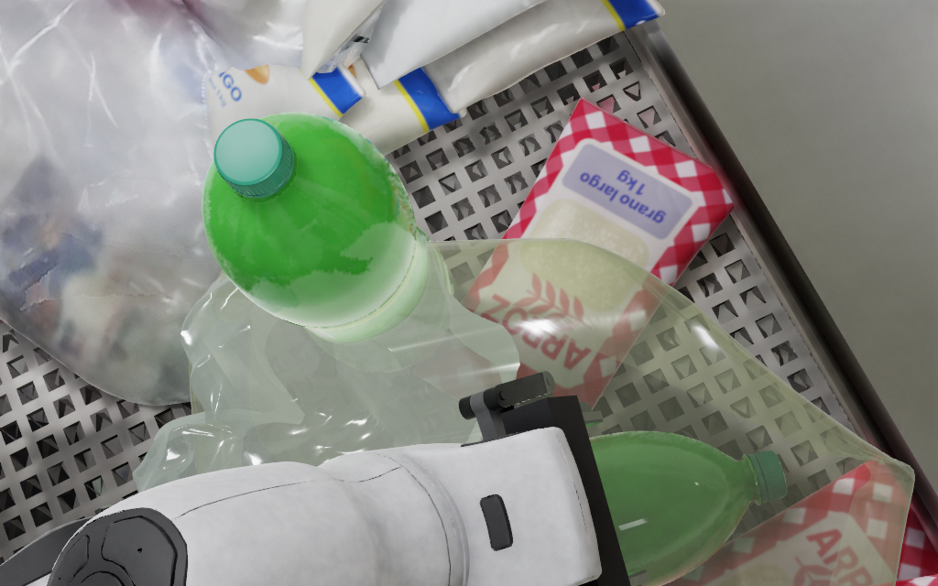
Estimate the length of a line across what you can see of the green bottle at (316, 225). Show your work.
Actual size ≈ 9.6 cm
Opposite edges: (242, 292), (389, 162)
Size in the image = √((389 - 242)² + (292 - 162)²) = 196 px
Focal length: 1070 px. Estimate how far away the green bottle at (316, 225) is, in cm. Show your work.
Distance from the camera = focal length × actual size / size in the image = 1070 × 9.6 / 196 = 52.4 cm
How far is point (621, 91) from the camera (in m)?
0.803
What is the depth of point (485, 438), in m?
0.547
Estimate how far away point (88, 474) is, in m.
0.783
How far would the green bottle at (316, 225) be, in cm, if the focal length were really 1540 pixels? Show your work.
Distance from the camera = focal length × actual size / size in the image = 1540 × 9.6 / 196 = 75.4 cm
